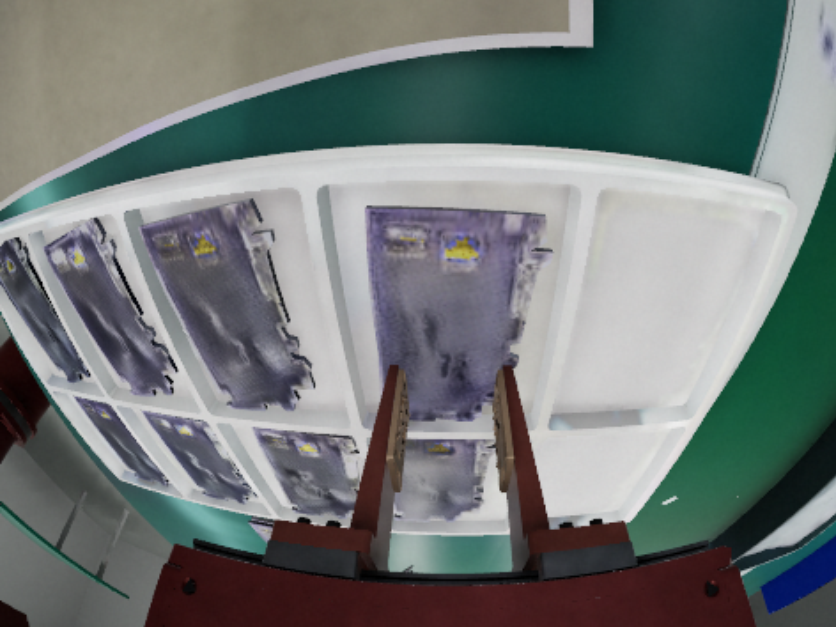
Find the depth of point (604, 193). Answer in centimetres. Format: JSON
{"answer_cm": 10.9}
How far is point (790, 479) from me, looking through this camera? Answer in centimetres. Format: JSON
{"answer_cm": 24.0}
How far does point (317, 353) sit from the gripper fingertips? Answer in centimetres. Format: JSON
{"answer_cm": 5.3}
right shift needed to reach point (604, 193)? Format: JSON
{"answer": true}
